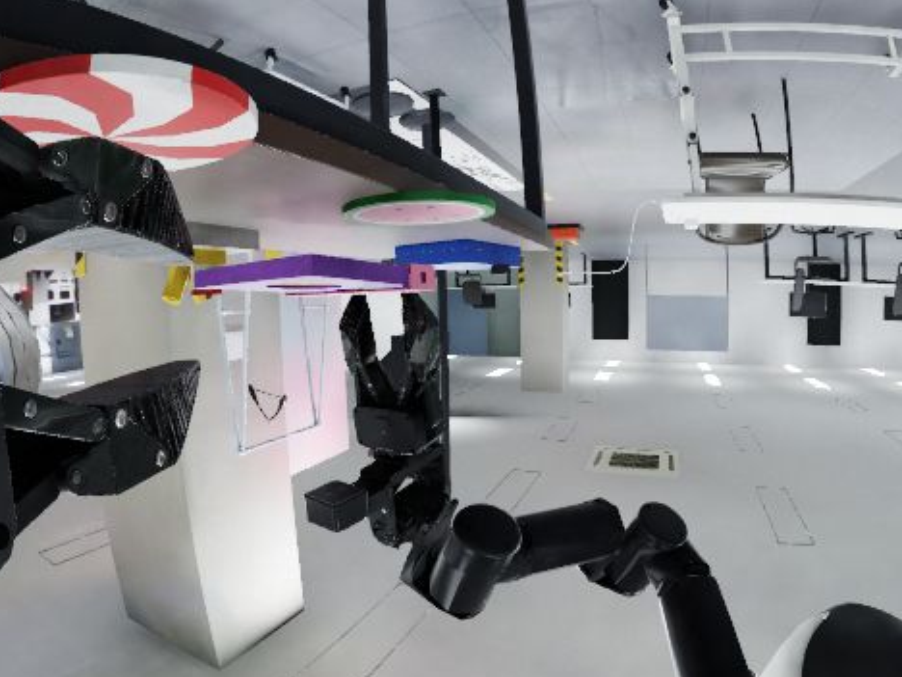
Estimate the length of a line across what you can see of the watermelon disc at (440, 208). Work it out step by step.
True span ≈ 12.7 cm
Edges: (341, 208), (495, 208)
Span in pixels = 495 − 341 = 154 px
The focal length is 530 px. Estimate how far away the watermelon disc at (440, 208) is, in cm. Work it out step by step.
Depth = focal length × true span ÷ span in pixels = 530 × 12.7 ÷ 154 = 43.7 cm
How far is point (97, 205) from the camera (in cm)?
11.3
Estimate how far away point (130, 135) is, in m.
0.19
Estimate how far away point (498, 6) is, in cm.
144.5
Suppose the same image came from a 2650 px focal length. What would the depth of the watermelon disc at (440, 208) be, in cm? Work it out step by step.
Depth = focal length × true span ÷ span in pixels = 2650 × 12.7 ÷ 154 = 218.5 cm
